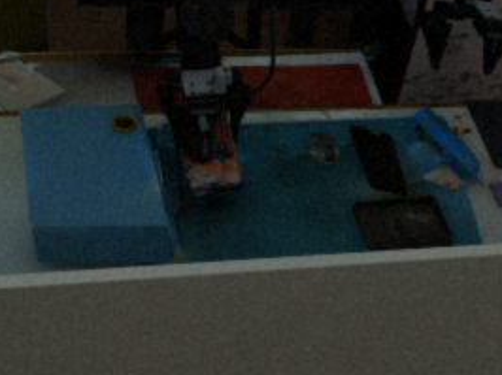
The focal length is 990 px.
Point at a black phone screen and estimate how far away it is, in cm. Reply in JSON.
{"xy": [365, 140], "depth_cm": 149.4}
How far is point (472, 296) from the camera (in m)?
1.11
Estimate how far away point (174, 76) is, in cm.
131.9
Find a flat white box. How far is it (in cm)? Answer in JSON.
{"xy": [21, 85], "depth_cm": 148.9}
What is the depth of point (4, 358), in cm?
99.1
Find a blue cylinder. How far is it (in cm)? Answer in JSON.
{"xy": [448, 151], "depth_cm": 148.0}
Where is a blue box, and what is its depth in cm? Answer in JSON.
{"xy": [68, 185], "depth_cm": 121.8}
